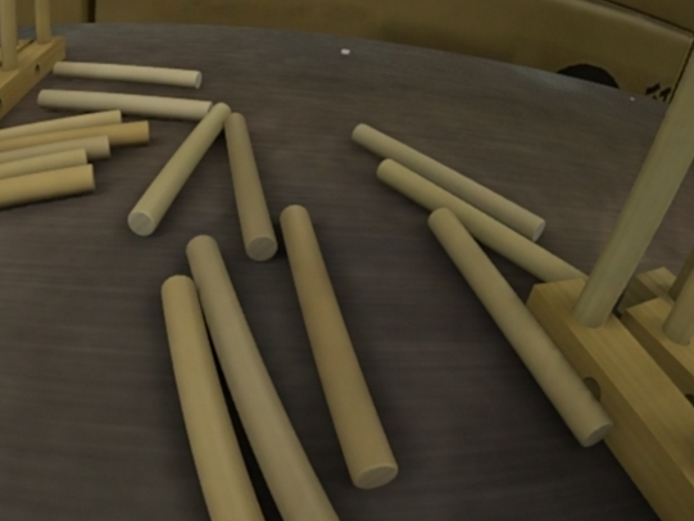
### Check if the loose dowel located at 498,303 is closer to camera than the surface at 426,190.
Yes

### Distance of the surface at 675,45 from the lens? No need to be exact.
44 cm

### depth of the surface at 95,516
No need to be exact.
9 cm

